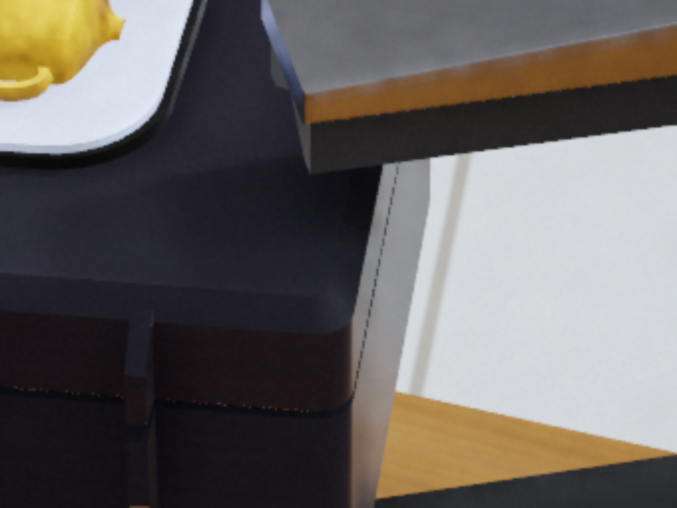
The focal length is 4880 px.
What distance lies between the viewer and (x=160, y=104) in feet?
1.871

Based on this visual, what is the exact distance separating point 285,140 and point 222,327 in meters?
0.032

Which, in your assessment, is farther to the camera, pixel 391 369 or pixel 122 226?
pixel 391 369

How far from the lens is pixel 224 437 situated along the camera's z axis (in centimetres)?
55.6

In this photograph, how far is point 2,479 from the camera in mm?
564

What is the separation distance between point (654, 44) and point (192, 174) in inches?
2.24

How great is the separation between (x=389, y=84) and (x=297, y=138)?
31 millimetres

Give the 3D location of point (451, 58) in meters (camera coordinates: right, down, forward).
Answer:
(0.013, -0.022, 0.542)

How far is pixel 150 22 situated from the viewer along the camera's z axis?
0.580 m

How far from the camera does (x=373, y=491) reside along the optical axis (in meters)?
0.591

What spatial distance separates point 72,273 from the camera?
0.549 metres

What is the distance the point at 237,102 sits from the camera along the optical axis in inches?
22.60

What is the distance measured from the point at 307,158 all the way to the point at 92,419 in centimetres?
4.0

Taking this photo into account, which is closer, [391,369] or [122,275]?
[122,275]

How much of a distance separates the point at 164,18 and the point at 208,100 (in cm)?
1.3

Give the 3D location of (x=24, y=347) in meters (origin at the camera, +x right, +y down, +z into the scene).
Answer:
(-0.035, 0.011, 0.551)

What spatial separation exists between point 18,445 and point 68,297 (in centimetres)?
2.2

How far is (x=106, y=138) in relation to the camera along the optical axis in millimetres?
564

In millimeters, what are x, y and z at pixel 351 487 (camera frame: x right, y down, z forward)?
(1, 27, 563)

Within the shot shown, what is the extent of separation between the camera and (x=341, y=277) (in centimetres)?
55.0
